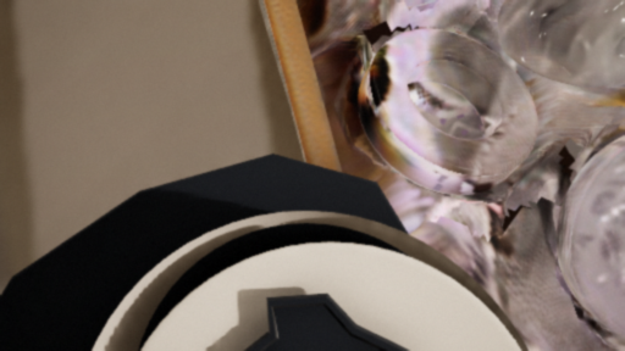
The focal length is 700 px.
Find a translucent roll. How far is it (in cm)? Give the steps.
Position in the image: (399, 56)
Endpoints: (381, 47), (509, 175)
Size in pixels = sqrt((509 - 381)^2 + (175 - 47)^2) = 181 px
Real size: about 6.0 cm
Distance = focal length * real size / size in pixels = 700 * 6.0 / 181 = 23.2 cm
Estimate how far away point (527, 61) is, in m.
0.247
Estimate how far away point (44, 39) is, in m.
0.329
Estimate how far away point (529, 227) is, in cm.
21.7
